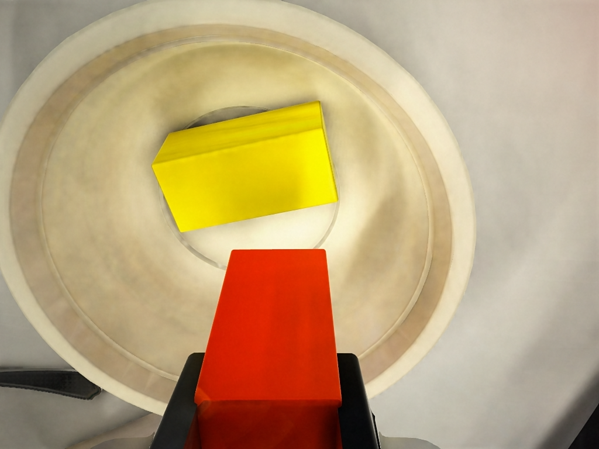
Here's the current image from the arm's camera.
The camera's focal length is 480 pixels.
- How far are the yellow block at (275, 161) and the surface at (83, 383) from each other in cm?
- 17.6 cm.
- What distance separates the red block at (279, 361) from the camera in cm?
- 10.2 cm.
- Which is farther from the spot the photo was taken from, the surface at (83, 383) or the yellow block at (275, 161)?
- The surface at (83, 383).
